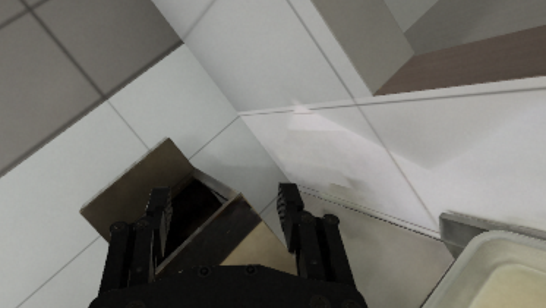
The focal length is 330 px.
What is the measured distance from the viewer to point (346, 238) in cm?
86.1

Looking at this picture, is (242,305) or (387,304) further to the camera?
(387,304)

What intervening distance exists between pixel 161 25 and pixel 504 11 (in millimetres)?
851

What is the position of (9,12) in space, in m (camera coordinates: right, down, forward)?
(-0.721, -0.384, 0.789)

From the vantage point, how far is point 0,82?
31.41 inches

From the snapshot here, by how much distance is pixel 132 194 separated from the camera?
2.714 ft

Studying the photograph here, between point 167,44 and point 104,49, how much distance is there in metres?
0.188

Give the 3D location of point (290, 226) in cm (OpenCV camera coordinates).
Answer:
(0.6, 3.1, 15.3)

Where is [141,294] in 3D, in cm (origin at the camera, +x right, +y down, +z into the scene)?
(-4.5, 4.6, 11.1)

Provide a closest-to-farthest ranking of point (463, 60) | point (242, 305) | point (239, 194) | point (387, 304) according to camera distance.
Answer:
point (242, 305) → point (463, 60) → point (239, 194) → point (387, 304)

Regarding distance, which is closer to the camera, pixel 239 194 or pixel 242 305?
pixel 242 305

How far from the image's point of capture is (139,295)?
110mm

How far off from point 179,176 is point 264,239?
376mm

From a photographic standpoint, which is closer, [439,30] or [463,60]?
[463,60]

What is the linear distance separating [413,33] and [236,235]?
0.654 meters

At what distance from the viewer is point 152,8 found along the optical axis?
0.956 m

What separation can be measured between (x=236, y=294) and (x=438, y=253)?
668 millimetres

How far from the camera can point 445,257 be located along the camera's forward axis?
674mm

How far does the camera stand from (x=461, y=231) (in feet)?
1.919

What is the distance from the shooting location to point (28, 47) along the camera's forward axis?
818mm

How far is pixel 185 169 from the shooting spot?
88.1 centimetres

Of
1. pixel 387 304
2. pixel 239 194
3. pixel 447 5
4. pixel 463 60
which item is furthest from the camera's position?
pixel 447 5

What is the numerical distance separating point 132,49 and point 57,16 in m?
0.218
